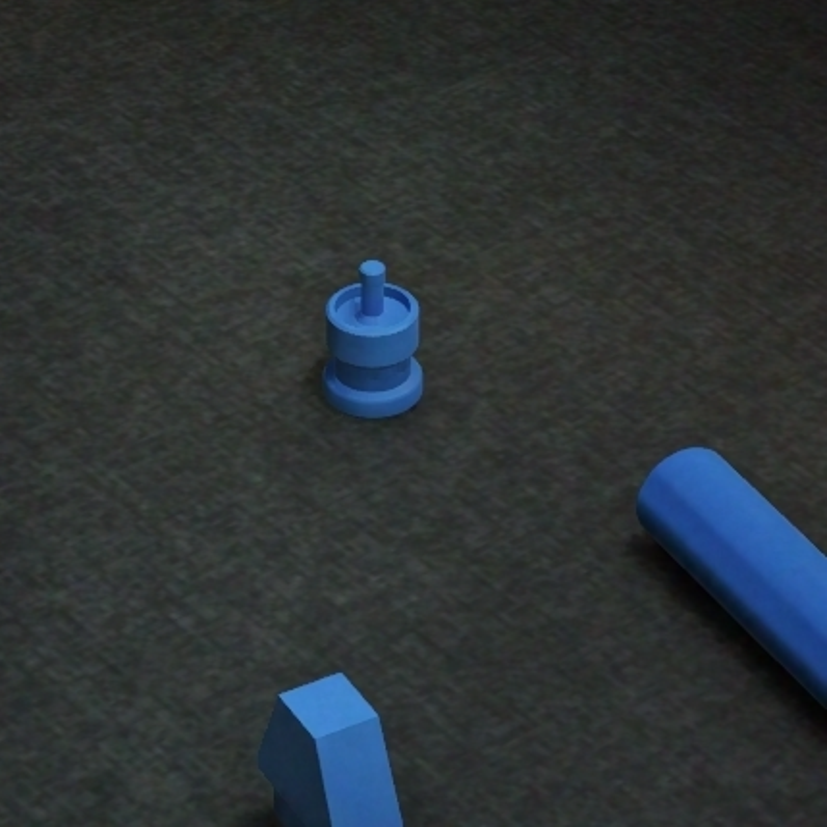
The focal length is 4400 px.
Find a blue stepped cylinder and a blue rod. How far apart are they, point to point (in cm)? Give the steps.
Blue stepped cylinder: pixel (390, 386), depth ≈ 64.1 cm
Blue rod: pixel (712, 506), depth ≈ 60.0 cm
Offset in the image plane ≈ 4.5 cm
Depth offset = 64.1 - 60.0 = 4.1 cm
Straight-line distance = sqrt(offset in the image plane^2 + depth offset^2) = sqrt(4.5^2 + 4.1^2) = 6.1 cm
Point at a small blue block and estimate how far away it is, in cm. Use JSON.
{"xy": [317, 766], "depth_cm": 54.8}
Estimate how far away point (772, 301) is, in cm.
66.4
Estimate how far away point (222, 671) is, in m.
0.597
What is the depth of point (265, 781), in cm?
57.9
